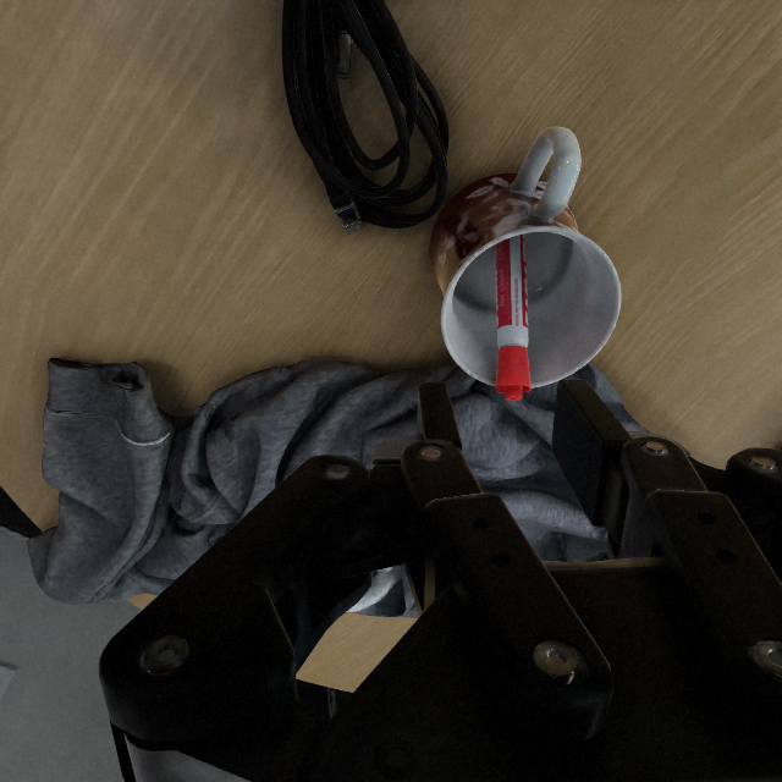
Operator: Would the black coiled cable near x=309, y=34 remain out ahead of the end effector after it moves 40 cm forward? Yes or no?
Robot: No
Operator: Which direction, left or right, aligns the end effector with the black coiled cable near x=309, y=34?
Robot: Left, that's it.
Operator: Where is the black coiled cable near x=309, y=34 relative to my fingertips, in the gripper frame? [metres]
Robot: It's 0.066 m to the left, 0.112 m up and 0.206 m forward.
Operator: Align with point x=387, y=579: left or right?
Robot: Left, as far as I can tell.
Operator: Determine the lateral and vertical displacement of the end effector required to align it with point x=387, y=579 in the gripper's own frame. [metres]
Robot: The alignment correction needed for point x=387, y=579 in the gripper frame is 0.027 m to the left and 0.271 m down.
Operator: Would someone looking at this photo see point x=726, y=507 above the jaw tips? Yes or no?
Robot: No.
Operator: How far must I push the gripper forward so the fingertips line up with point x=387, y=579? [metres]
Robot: About 0.249 m along the axis.
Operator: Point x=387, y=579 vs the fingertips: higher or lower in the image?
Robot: In the image, point x=387, y=579 appears lower than the fingertips.
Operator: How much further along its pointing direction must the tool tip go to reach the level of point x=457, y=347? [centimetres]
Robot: I'd say 16.4 cm.
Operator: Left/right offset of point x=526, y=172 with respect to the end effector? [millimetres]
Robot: It comes to 48 mm to the right.
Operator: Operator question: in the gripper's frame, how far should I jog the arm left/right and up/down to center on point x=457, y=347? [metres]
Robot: Aligning the claw with point x=457, y=347 in the gripper frame takes 0.010 m to the right and 0.040 m down.
